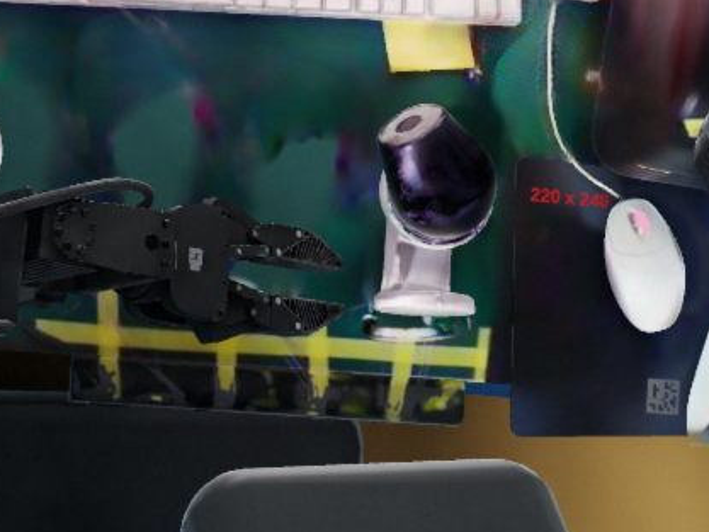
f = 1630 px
Tell me which of the point at (80, 282) and the point at (405, 247) sits nearer to the lens. Of the point at (80, 282) and the point at (405, 247), the one in front from the camera's view is the point at (80, 282).
Tell me which of the point at (138, 388) and the point at (400, 430) sits nearer to the lens. Of the point at (138, 388) and the point at (400, 430), the one in front from the camera's view is the point at (138, 388).
If I'm looking through this camera, how far away is the white computer mouse located at (635, 262) (feet)? The white computer mouse located at (635, 262) lies at roughly 4.3 feet from the camera.
